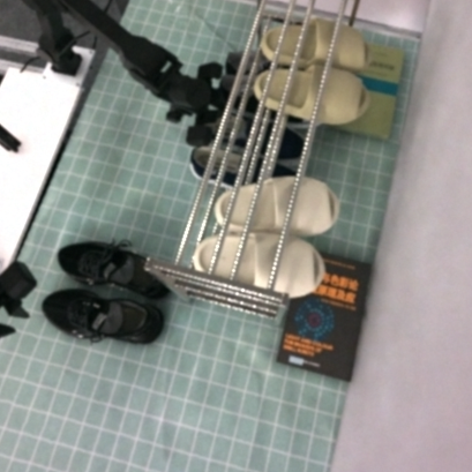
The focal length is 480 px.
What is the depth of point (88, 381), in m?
1.038
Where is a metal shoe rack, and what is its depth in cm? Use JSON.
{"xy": [186, 284], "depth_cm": 89.2}
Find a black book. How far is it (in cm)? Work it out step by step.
Position in the image: (304, 344)
Opposite edges: (313, 372), (339, 256)
Size in pixels = sqrt((339 - 313)^2 + (372 - 256)^2) = 119 px
Real size: about 25.7 cm
Depth = focal length * real size / size in pixels = 480 * 25.7 / 119 = 103.7 cm
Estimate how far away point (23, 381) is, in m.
1.037
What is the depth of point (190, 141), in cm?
103.7
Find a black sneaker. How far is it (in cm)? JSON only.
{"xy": [119, 264], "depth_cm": 102.1}
